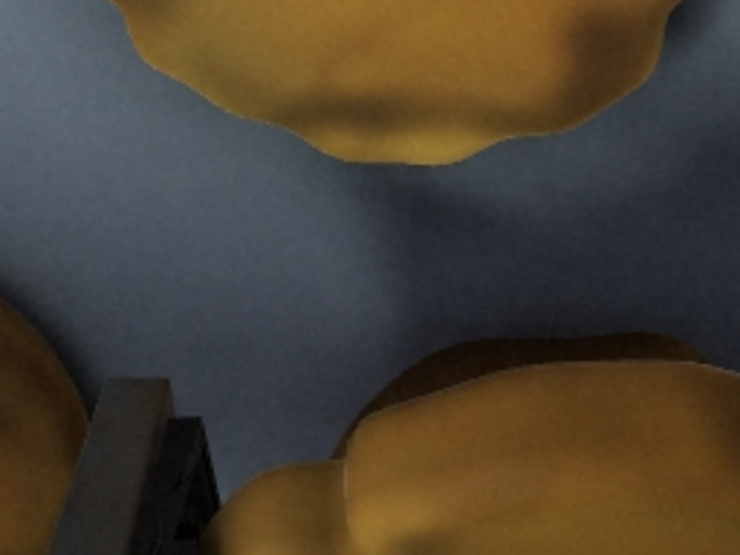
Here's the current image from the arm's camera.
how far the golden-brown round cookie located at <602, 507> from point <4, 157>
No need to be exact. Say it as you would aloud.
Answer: seven centimetres
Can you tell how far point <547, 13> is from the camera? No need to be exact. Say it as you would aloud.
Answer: fourteen centimetres
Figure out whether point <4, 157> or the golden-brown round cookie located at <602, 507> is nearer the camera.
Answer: the golden-brown round cookie located at <602, 507>
